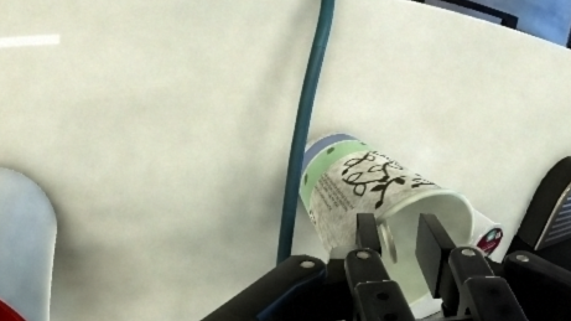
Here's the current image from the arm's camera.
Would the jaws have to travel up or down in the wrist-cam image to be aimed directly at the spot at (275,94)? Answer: up
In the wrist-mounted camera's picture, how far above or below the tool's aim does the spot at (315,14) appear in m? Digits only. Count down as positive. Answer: -0.106
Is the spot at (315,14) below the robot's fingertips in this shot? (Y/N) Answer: N
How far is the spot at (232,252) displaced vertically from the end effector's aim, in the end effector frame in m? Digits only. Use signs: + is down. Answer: 0.069
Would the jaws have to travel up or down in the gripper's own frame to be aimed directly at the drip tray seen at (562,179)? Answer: down
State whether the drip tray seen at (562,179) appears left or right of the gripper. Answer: right
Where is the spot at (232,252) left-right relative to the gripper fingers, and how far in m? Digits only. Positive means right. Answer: -0.106
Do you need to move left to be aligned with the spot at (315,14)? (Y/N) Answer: Y
